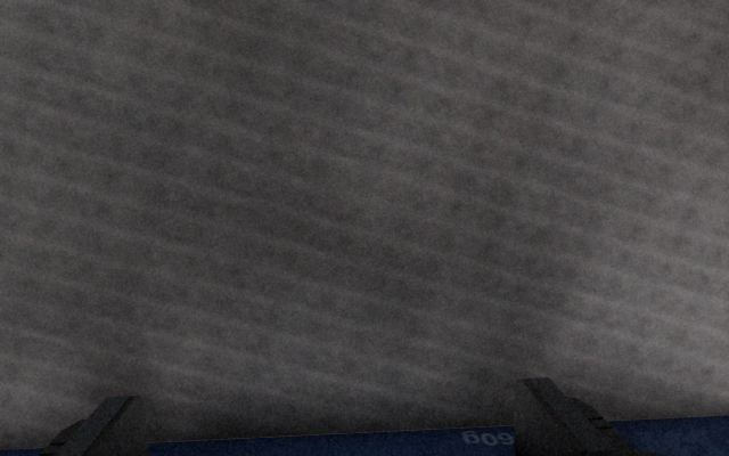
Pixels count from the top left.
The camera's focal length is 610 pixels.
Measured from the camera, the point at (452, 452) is 14.9 centimeters away.
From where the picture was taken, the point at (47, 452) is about 11.8 centimeters away.
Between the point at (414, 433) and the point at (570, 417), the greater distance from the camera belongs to the point at (414, 433).
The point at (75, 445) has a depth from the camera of 11.2 centimeters.
